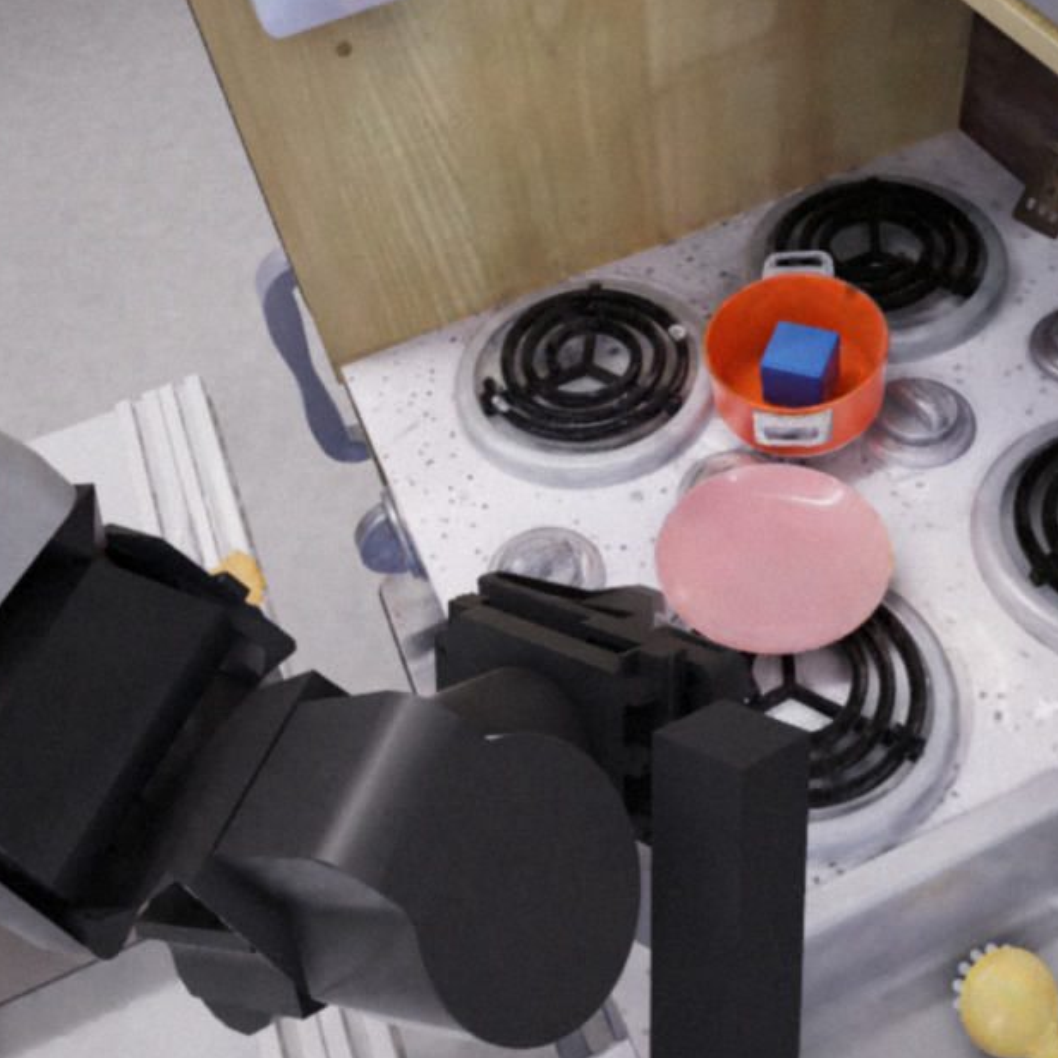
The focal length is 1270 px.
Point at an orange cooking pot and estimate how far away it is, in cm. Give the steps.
Pixel: (741, 376)
Edge pixels: (730, 430), (866, 293)
Size in the image = √((866 - 730)² + (430 - 293)²) = 193 px
Real size ≈ 9.0 cm
Distance = focal length · real size / size in the image = 1270 · 9.0 / 193 = 59.2 cm
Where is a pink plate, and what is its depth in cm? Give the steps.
Pixel: (821, 577)
Edge pixels: (654, 559), (893, 559)
Size in the image = 893 - 654 = 239 px
Real size ≈ 9.8 cm
Distance = focal length · real size / size in the image = 1270 · 9.8 / 239 = 52.1 cm
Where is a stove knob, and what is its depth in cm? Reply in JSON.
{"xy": [923, 406], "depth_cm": 58.4}
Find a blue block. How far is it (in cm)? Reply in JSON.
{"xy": [813, 363], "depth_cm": 59.0}
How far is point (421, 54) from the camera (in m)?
0.57
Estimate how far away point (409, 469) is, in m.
0.63
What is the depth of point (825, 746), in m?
0.49
